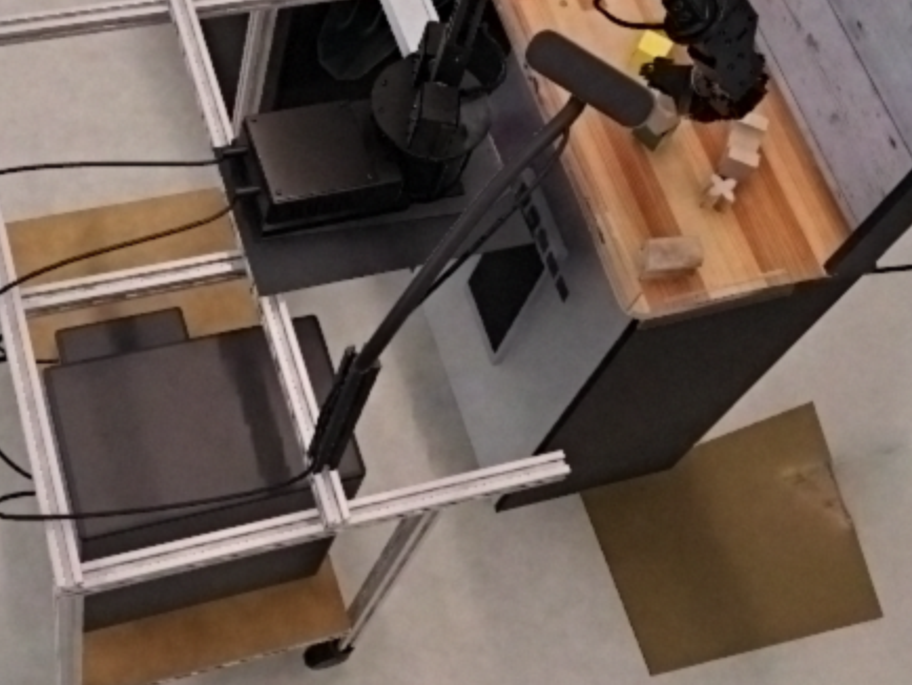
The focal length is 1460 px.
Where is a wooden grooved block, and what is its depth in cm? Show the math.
Pixel: (673, 253)
Edge pixels: (639, 260), (703, 254)
Size in pixels = √((703 - 639)² + (260 - 254)²) = 64 px
True size ≈ 5.7 cm
Depth = focal length × true size / size in pixels = 1460 × 5.7 / 64 = 130.0 cm
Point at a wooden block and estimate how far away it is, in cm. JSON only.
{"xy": [744, 156], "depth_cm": 136.2}
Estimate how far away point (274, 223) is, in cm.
121.8
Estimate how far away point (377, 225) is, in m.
1.254
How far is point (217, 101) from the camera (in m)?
1.305
